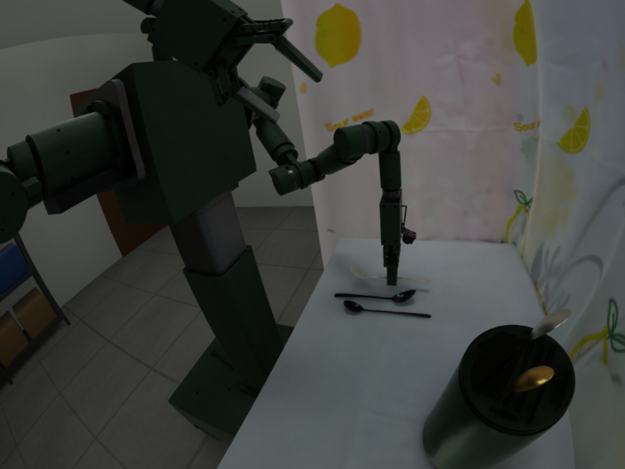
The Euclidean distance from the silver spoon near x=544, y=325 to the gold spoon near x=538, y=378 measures 7.4 cm.
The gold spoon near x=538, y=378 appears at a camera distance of 14.8 cm.
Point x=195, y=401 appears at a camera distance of 82.6 cm.
